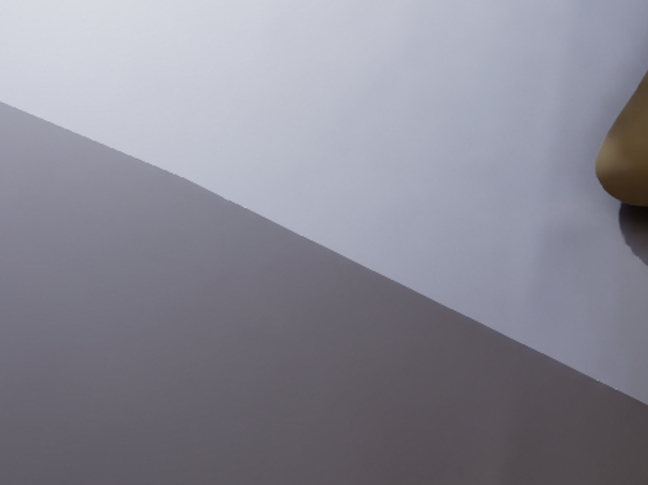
(1) Estimate how far from the lens the point at (415,287) is. (Unit: feet) Just the number.
Solution: 4.1
(2) Can you tell how far the point at (286,122) is from the camera? (Unit: feet) Just the number.
Solution: 4.1
(3) What's the depth to the point at (424,8)? (Unit: feet) Just the number.
Solution: 4.2
(4) Find the distance between the point at (449,248) and the camera. (Unit: feet) Just the number.
Solution: 4.1
(5) What's the depth of the point at (91,475) in this frame? (Unit: feet) Just the number.
Solution: 4.0
(6) Straight-line distance, the point at (208,115) to the point at (91,475)? (Unit: feet) Just the number.
Solution: 0.3
(7) does the point at (208,115) sit further than 2 feet away from the lens
Write 1 for yes and 0 for no.
Solution: 1
